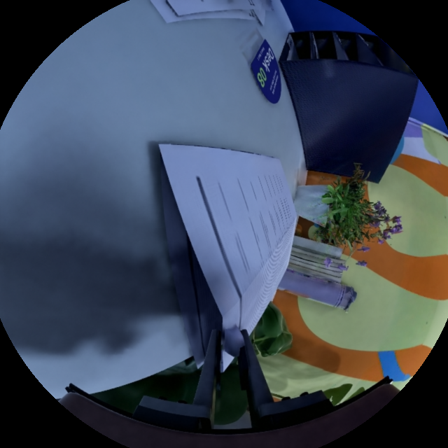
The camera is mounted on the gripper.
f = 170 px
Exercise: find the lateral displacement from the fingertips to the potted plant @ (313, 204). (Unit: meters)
Right 0.211 meters.
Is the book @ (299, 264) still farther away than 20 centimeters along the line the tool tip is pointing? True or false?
True.
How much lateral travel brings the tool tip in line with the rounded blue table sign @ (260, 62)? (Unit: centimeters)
Right 4.3 centimeters.
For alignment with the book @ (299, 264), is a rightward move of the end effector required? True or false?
True.
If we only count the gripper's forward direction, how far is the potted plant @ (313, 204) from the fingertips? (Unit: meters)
0.248 meters.
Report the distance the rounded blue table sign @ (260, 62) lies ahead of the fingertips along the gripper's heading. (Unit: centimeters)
1.7 centimeters.
